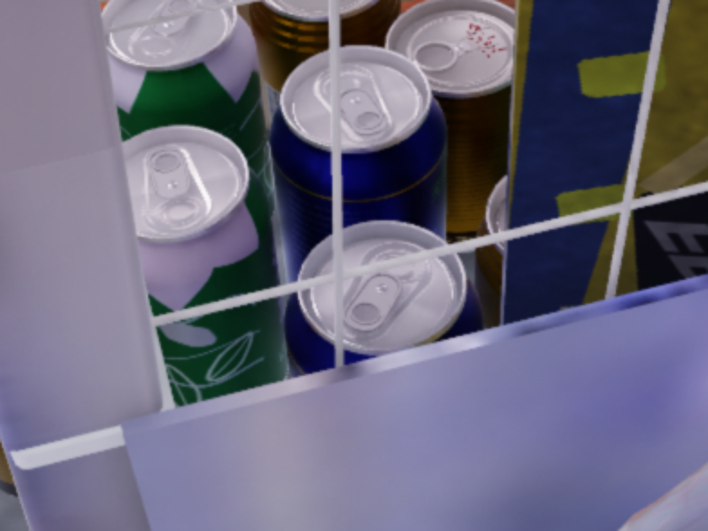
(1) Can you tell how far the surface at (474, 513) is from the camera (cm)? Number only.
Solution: 36.8
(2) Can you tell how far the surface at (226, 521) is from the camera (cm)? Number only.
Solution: 33.9
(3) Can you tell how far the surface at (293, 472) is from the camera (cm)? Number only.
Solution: 33.2
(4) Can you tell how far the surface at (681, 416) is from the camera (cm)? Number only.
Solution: 36.1
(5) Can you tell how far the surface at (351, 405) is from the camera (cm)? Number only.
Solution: 31.9
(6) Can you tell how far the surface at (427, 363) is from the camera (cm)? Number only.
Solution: 31.5
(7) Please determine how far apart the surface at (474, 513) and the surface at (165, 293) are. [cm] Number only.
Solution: 16.4
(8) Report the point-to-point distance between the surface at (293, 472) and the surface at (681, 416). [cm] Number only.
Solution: 10.0
